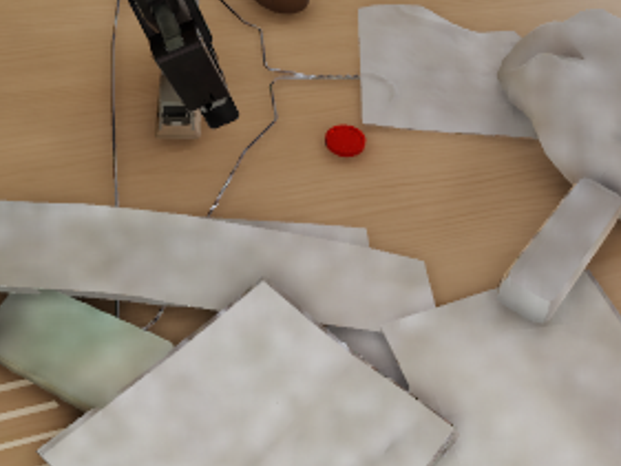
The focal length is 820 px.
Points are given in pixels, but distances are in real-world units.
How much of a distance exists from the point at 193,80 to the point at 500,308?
24.5 cm

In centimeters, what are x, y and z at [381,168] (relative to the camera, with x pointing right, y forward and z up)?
(5.6, 63.1, 5.0)

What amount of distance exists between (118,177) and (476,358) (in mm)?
287

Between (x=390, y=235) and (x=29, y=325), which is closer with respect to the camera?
(x=29, y=325)

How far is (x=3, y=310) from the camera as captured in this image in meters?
0.51

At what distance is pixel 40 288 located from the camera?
50.5 cm

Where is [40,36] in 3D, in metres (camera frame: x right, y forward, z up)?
(-0.220, 0.701, 0.162)

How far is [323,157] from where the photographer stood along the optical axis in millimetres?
635

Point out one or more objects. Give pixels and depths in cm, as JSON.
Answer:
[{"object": "folded white napkins", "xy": [224, 458], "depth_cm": 46.2}, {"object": "white napkin", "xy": [604, 429], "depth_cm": 47.4}]

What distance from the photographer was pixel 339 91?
2.250 ft

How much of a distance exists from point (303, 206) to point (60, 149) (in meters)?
0.18

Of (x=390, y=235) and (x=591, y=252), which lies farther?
(x=390, y=235)

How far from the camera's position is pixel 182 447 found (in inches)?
18.25

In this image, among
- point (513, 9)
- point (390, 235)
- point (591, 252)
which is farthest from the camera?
point (513, 9)

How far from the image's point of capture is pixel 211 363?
491 millimetres

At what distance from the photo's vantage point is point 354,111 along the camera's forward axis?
2.203ft

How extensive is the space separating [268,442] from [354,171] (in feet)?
0.78

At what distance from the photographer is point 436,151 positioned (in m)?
0.65
